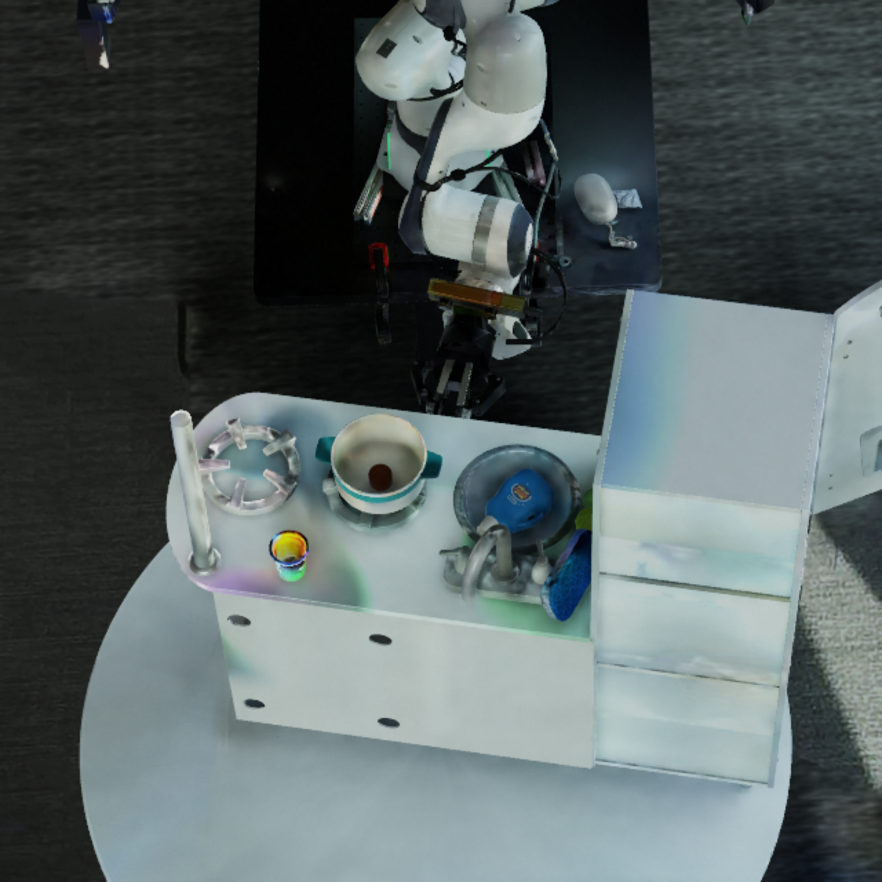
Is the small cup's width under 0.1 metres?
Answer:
Yep.
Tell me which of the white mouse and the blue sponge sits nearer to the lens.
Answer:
The blue sponge.
